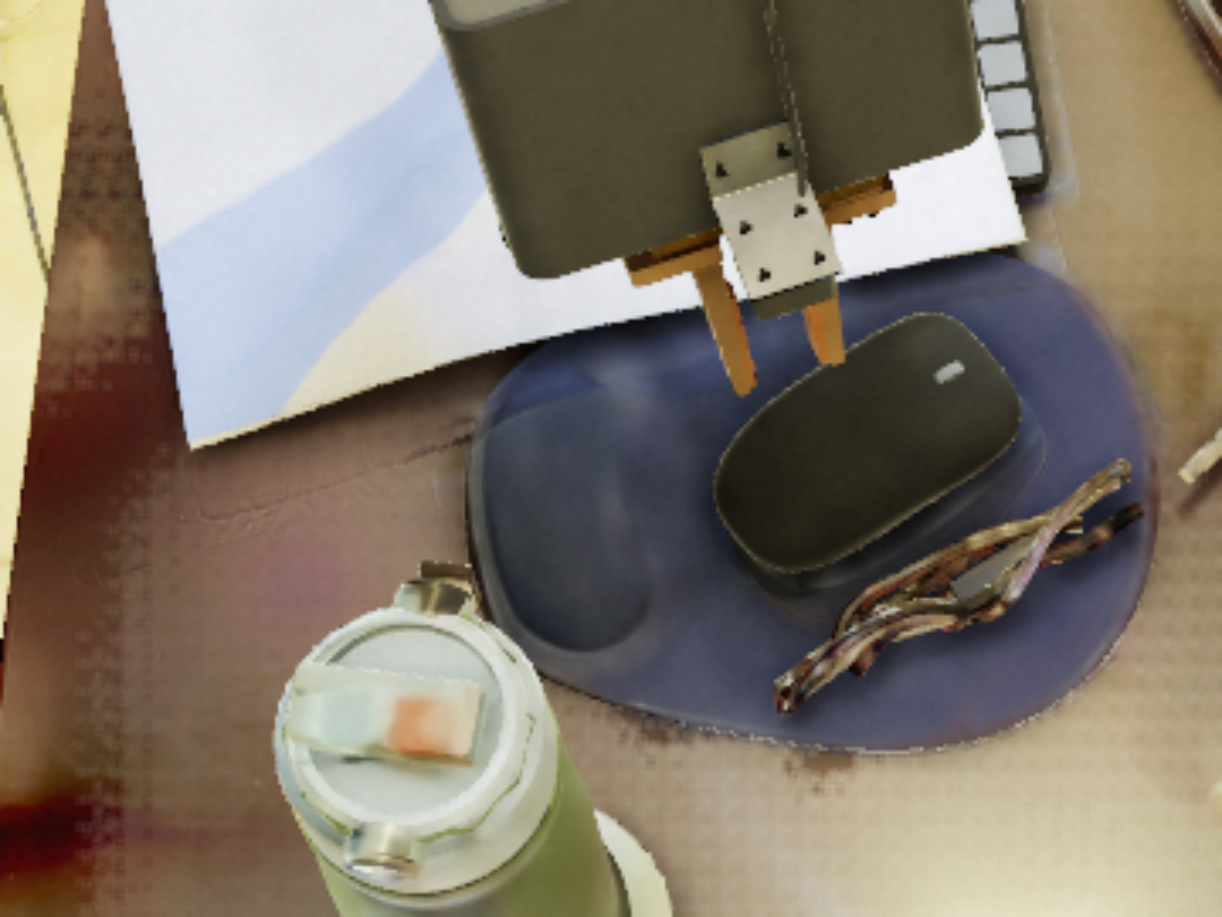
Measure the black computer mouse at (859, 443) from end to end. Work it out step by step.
Physical size ≈ 10.9 cm
Edge pixels: (727, 529), (994, 358)
Size in pixels = sqrt((994 - 727)^2 + (529 - 358)^2) = 317 px
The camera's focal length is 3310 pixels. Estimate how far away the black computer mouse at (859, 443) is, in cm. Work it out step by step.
Depth = focal length * physical size / size in pixels = 3310 * 10.9 / 317 = 113.8 cm
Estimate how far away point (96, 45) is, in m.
1.200
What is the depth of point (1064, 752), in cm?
109.0
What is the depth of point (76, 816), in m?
1.085
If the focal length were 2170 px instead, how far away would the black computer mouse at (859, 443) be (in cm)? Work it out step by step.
Depth = focal length * physical size / size in pixels = 2170 * 10.9 / 317 = 74.6 cm
